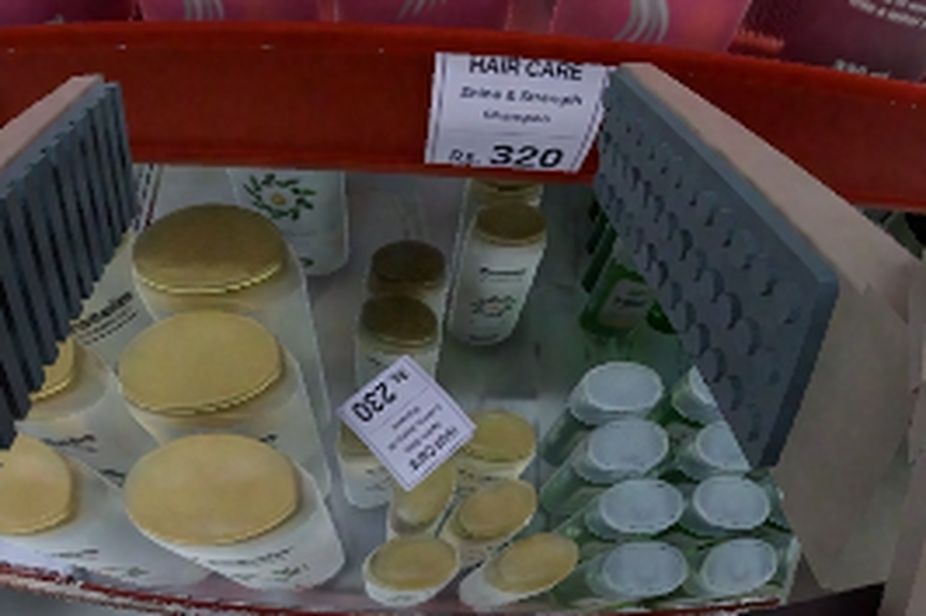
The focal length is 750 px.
Please report the distance between the fingertips and the large gold capped white bottle near (x=207, y=370).
roughly 16.0 centimeters
how much do i slide the jaws over and up or down so they're lined up on the white price label near (x=419, y=426)
2.0 centimeters to the right, 18.2 centimeters down
Tell me how much farther the gripper must advance to line up with the white price label near (x=419, y=426).
roughly 13.7 centimeters
Do I correct left or right to get aligned with point (x=454, y=321)?
right
gripper to point (x=398, y=516): go left or go right?
right
What's the offset between my fingertips and point (x=381, y=328), per axis of my own frame?
0.5 centimeters to the right, 16.0 centimeters down, 17.9 centimeters forward
